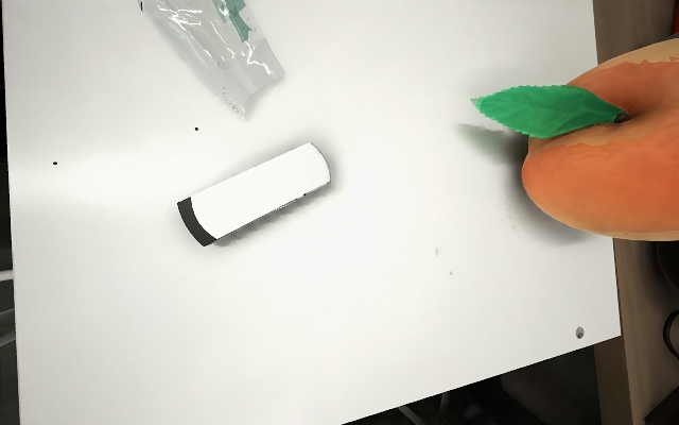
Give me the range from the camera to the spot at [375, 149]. About 0.096 m
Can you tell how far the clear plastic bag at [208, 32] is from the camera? About 0.070 m
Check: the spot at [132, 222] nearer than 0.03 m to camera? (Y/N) N
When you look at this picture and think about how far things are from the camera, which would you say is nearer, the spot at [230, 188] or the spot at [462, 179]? The spot at [230, 188]
